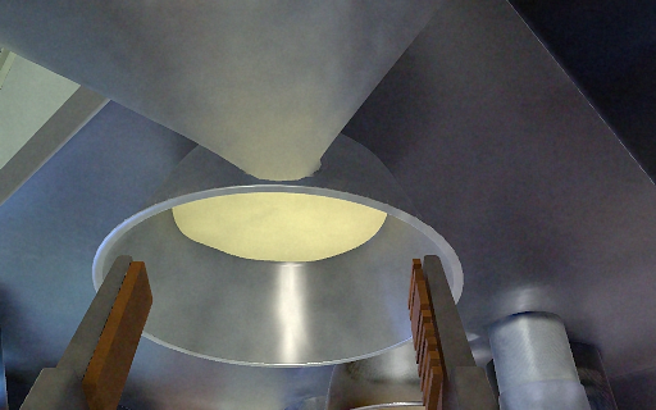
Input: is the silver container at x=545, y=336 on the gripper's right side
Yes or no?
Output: Yes
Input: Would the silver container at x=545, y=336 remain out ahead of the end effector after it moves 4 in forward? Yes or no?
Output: Yes
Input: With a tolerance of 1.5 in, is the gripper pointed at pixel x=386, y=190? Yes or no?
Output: No
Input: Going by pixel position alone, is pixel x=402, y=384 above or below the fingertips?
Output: Below
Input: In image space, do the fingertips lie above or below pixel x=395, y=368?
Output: Above
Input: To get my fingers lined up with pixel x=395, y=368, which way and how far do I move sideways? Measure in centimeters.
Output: right by 6.7
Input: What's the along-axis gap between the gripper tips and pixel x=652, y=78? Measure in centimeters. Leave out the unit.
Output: 14.0
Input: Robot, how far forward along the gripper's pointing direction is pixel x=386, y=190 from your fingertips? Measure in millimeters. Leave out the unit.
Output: 99
